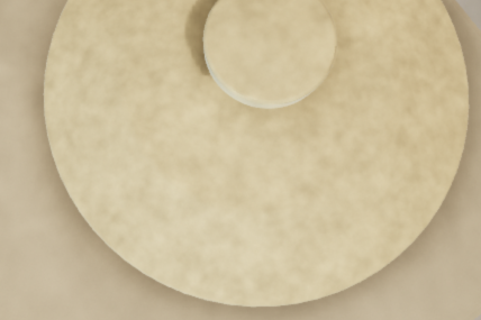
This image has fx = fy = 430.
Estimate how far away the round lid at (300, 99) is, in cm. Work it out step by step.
True span ≈ 13.1 cm
Edge pixels: (44, 99), (468, 99)
Apparent span = 468 - 44 = 424 px
Depth = focal length · true span / apparent span = 430 · 13.1 / 424 = 13.3 cm
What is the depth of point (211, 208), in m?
0.12
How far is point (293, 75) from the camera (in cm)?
9.5
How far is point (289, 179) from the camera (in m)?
0.12
